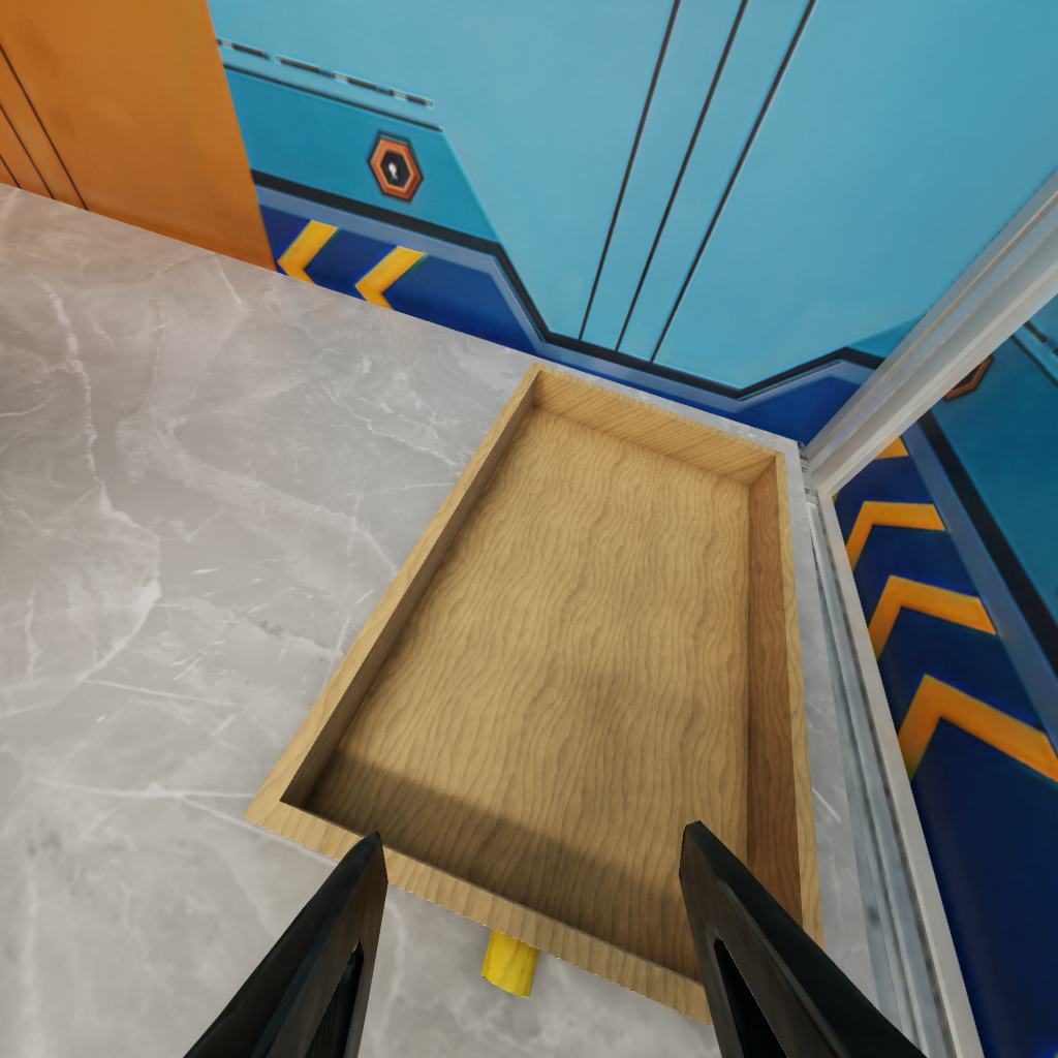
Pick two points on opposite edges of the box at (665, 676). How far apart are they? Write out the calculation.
True size ≈ 30.1 cm
Opposite edges: (483, 961), (787, 486)
Size in pixels = √((787 − 483)² + (961 − 486)²) = 564 px
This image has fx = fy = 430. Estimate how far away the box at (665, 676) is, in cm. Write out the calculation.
Depth = focal length × true size ÷ size in pixels = 430 × 30.1 ÷ 564 = 22.9 cm
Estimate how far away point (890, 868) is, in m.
0.220
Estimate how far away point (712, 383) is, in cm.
42.1
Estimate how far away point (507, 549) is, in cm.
27.2
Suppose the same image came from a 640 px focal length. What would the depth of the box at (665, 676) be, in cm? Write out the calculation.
Depth = focal length × true size ÷ size in pixels = 640 × 30.1 ÷ 564 = 34.2 cm
